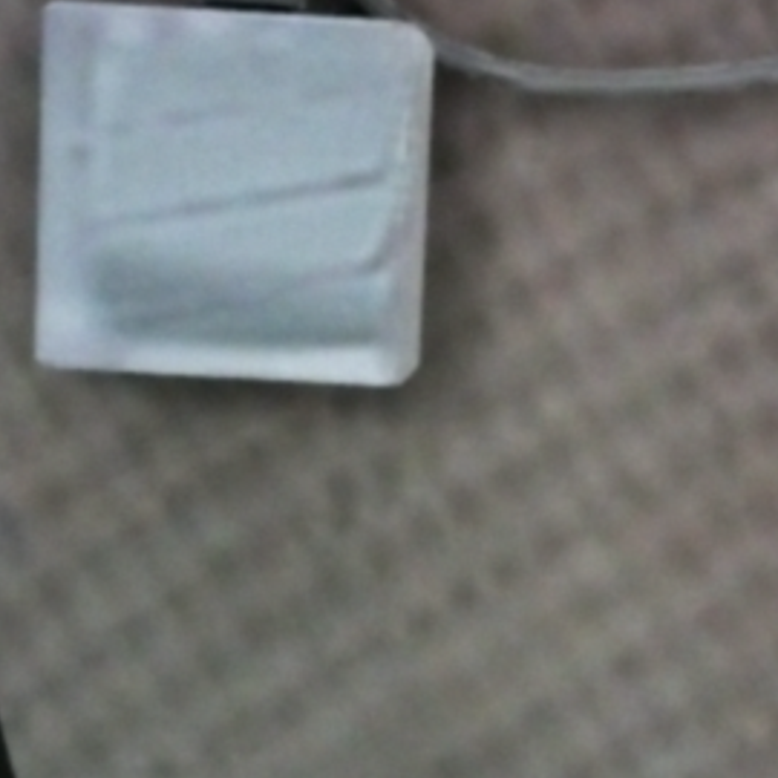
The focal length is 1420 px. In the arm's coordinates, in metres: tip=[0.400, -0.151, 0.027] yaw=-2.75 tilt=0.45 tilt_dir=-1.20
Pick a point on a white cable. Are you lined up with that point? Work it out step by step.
White cable: pixel (520, 76)
Going straight down, the gripper lands at: (492, 527)
Gap right in the picture ≈ 0.004 m
Gap up in the picture ≈ 0.070 m
Picture right, in the arm's axes = (cos(yaw), sin(yaw)) = (cos(-2.75), sin(-2.75)) = (-0.924, -0.382)
Picture up, in the arm's axes = (-sin(yaw), cos(yaw)) = (0.382, -0.924)
Move = gap right × picture right + gap up × picture up = 0.004 × (-0.924, -0.382) + 0.070 × (0.382, -0.924) = (0.023, -0.066) m
Goal = tip + move = (0.400, -0.151) + (0.023, -0.066) = (0.423, -0.217) m
Distance to move = √(0.023² + (-0.066)²) = 0.070 m
Lined up (within 0.02 m)? 0.070 ≥ 0.02, so no
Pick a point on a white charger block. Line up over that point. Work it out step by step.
White charger block: pixel (231, 231)
Going straight down, the gripper lands at: (492, 527)
Gap right in the picture ≈ -0.035 m
Gap up in the picture ≈ 0.046 m
Picture right, in the arm's axes = (cos(yaw), sin(yaw)) = (cos(-2.75), sin(-2.75)) = (-0.924, -0.382)
Picture up, in the arm's axes = (-sin(yaw), cos(yaw)) = (0.382, -0.924)
Move = gap right × picture right + gap up × picture up = -0.035 × (-0.924, -0.382) + 0.046 × (0.382, -0.924) = (0.050, -0.029) m
Goal = tip + move = (0.400, -0.151) + (0.050, -0.029) = (0.450, -0.180) m
Distance to move = √(0.050² + (-0.029)²) = 0.058 m
Lined up to begin with (within 0.02 m)? 0.058 ≥ 0.02, so no
